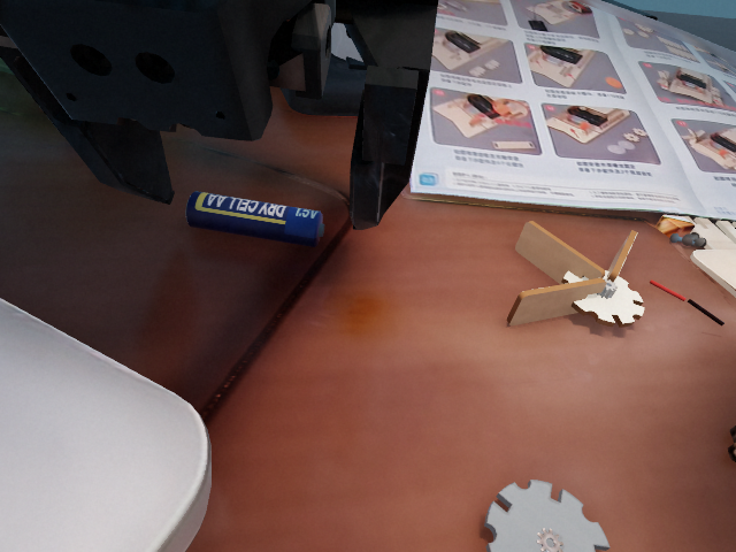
Operator: Of the spot at (432, 117) and the blue battery @ (294, 224), is the latter farther from the camera?
Robot: no
Operator: What is the distance between the spot at (374, 110) and the partly assembled paddle wheel @ (588, 284), measured point to point?
Robot: about 0.101 meters
Operator: Compared with the notched gear wheel @ (536, 520), is the partly assembled paddle wheel @ (588, 284) closer to the camera?
Robot: no
Operator: Camera distance of the orange small block @ (683, 225)?
Robot: about 0.205 meters
Operator: Say the depth of the spot at (400, 182).
Robot: about 0.128 meters
Operator: Less than 0.05 meters between the lens and the spot at (41, 100)?
Robot: no
